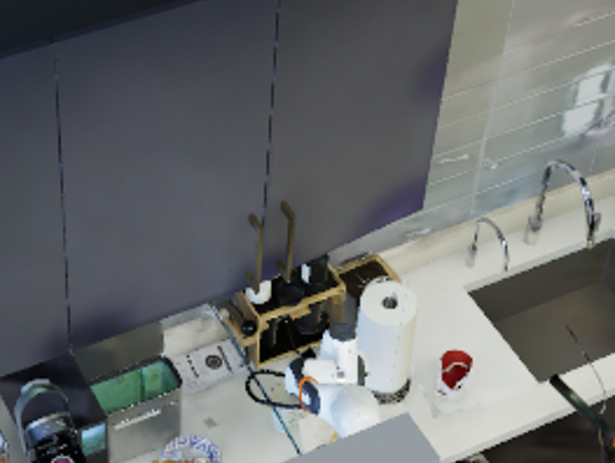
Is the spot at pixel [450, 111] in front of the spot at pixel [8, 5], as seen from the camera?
nope

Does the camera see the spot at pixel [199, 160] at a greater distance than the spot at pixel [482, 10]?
nope

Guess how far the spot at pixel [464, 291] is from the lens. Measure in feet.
around 16.0 feet

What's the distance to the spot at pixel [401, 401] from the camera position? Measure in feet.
around 15.1 feet

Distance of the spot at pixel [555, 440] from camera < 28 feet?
yep

